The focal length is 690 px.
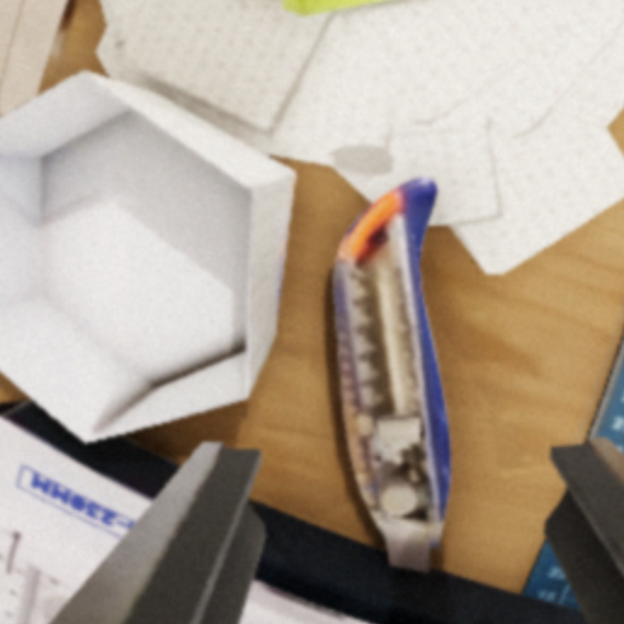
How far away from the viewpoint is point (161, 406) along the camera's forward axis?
0.201 m

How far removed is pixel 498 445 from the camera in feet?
0.735

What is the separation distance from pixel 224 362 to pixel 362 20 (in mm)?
119

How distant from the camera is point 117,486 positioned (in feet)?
0.675

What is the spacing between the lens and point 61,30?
22.1cm

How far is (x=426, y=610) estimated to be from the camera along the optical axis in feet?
0.669

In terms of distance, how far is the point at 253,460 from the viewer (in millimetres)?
131

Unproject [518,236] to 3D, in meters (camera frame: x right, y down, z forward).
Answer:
(0.064, -0.022, 0.209)

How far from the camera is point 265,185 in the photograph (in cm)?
17.7

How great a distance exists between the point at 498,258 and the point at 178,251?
0.104 meters

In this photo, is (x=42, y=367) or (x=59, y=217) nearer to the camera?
(x=42, y=367)

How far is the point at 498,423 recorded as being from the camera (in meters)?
0.223

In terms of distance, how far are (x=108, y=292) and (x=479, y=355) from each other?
0.126 metres

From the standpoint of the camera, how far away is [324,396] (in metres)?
0.230

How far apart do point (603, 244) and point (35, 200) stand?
19.3cm

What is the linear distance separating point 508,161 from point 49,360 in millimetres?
157

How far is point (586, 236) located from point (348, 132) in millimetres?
83

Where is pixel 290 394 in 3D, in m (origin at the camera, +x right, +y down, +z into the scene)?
(-0.007, 0.028, 0.232)

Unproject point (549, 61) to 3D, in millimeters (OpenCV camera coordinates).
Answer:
(74, -76, 196)
